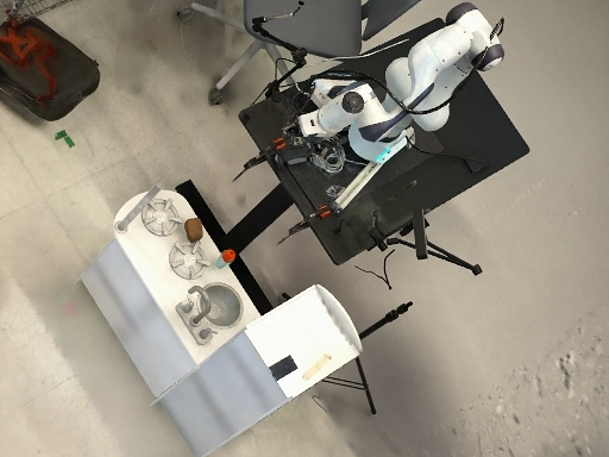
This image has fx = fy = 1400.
As far as I can tell, the grey burner grate @ x=163, y=223 is 4.61 metres from the camera.
The range from the camera to the spot at x=450, y=25 is 4.09 metres.
The range from the camera to the white curved panel @ x=337, y=306 is 4.31 metres.
In camera coordinates, the brown toy @ x=192, y=236 has a depth of 4.60 metres.
The camera is separated from the spot at x=346, y=152 by 4.69 metres.
